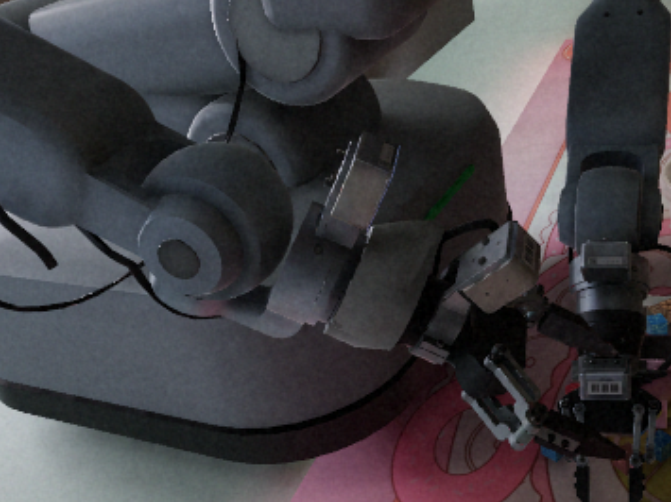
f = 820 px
Q: how far is the spot at pixel (x=384, y=353) from the spot at pixel (x=426, y=251) in real life
Give it in cm.
A: Around 32.1 cm
Q: Distance, the spot at pixel (x=670, y=385) to the spot at pixel (x=454, y=304) in cm?
A: Around 40.9 cm
Q: What is the distance between the camera and the spot at pixel (x=670, y=385) in cm?
A: Around 79.2 cm
Q: Compare the depth of the spot at pixel (x=454, y=304) and the spot at pixel (x=360, y=29); which is closer to the camera?
A: The spot at pixel (x=454, y=304)
